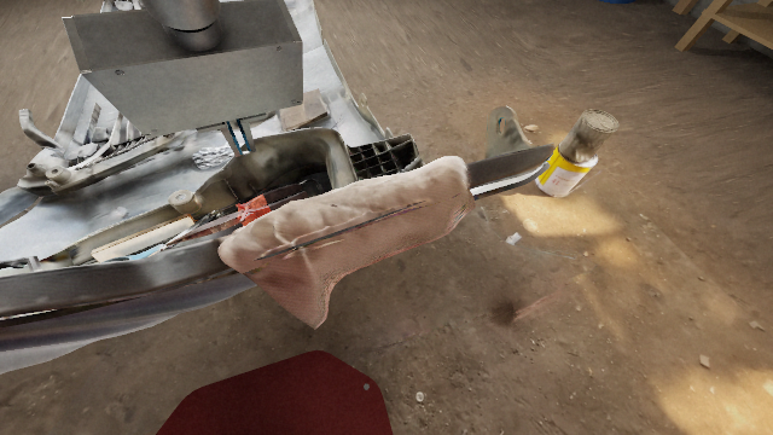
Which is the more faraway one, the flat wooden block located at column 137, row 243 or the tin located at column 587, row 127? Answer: The tin, by depth.
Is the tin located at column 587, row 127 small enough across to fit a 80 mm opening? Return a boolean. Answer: False
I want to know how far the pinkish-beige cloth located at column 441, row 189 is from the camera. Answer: 136 mm or so.
